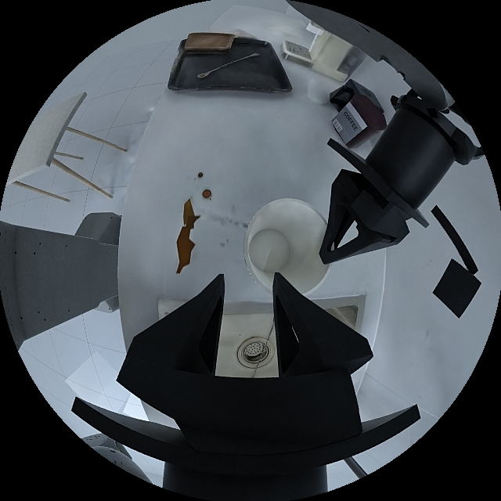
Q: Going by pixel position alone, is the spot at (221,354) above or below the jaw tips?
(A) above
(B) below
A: B
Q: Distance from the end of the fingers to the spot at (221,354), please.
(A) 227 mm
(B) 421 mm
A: B
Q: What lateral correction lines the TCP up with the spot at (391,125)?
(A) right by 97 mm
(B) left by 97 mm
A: A
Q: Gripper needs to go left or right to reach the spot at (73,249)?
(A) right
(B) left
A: B
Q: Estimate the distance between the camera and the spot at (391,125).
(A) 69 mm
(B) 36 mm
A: A
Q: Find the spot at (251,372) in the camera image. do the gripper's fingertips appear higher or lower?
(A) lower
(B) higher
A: B
